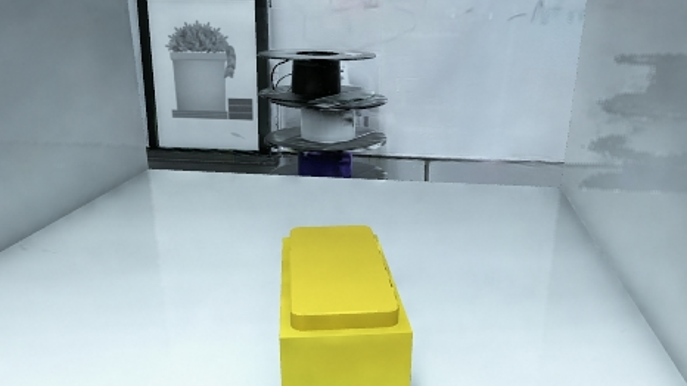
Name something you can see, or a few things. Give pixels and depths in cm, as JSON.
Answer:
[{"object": "filament spool", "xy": [304, 87], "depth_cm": 99.2}, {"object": "toy block", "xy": [353, 351], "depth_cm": 13.9}, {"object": "black framed portrait", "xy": [187, 68], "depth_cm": 121.5}]

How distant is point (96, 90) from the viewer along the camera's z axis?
36.2cm

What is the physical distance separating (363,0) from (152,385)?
106.1 cm

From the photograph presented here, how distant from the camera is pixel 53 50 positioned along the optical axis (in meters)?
0.32

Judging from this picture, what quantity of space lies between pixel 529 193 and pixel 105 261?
9.85 inches

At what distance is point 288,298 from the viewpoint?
0.510 feet

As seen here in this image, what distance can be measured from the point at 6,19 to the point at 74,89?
59 millimetres

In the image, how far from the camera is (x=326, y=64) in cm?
98.0

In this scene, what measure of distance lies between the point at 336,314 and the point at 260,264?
136mm

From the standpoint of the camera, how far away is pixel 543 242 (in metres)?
0.29

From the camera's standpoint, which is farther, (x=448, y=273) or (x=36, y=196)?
(x=36, y=196)

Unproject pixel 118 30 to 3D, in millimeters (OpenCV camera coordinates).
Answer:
(-143, -103, 385)

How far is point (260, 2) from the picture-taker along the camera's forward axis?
1163 mm

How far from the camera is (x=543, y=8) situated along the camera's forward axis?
110.6 cm

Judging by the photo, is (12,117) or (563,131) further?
(563,131)

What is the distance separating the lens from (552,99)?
115.0 centimetres

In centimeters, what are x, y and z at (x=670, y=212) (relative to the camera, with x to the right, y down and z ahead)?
(11.3, 0.7, 20.5)

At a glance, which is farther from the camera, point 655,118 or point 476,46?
point 476,46
